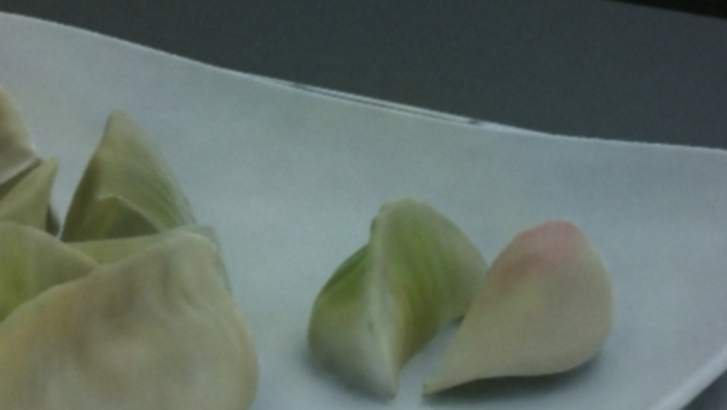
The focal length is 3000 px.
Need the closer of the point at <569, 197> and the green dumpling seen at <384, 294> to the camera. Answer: The green dumpling seen at <384, 294>
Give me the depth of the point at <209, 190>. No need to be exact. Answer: 58 cm
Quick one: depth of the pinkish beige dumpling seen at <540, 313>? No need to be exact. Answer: 47 cm
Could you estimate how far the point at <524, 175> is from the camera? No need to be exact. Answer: 56 cm
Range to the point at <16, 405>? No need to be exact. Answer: 44 cm
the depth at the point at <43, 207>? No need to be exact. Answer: 51 cm
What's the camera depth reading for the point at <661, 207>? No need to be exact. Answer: 53 cm
